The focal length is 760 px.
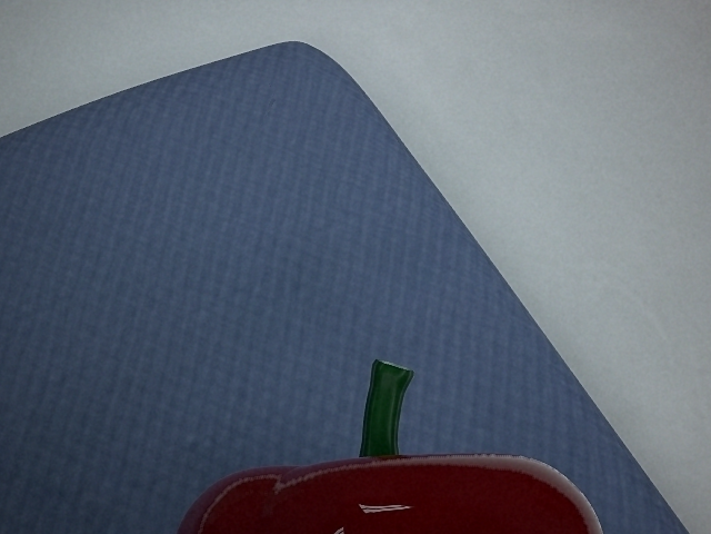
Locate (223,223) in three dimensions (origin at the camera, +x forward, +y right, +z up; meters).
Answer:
(0.266, -0.046, 0.015)

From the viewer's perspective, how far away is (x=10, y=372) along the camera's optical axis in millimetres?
241

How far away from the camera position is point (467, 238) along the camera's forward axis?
0.903 feet

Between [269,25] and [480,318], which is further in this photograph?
[269,25]

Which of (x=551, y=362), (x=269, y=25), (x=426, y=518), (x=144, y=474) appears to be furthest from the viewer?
(x=269, y=25)

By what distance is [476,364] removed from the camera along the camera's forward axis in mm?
247

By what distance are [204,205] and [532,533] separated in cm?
18.7

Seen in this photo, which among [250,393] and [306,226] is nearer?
[250,393]

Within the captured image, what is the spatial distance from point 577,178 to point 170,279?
0.594 feet

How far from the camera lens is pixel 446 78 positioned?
35.3 cm

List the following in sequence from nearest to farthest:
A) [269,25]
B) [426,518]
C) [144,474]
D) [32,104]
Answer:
[426,518] → [144,474] → [32,104] → [269,25]

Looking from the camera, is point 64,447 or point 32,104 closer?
point 64,447

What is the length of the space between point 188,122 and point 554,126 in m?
0.164

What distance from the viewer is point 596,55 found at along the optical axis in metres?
0.362

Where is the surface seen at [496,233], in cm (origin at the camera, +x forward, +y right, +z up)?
(32.0, 5.9, 1.4)

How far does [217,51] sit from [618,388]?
9.07 inches

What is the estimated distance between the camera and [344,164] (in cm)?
27.9

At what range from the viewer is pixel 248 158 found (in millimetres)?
278

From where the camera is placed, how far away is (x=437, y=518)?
0.108 m

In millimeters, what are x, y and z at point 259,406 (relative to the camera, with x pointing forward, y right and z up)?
(239, -30, -44)

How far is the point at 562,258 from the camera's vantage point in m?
0.315

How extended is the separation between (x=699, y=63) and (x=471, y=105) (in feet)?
0.369

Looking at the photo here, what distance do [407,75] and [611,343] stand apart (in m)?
0.151
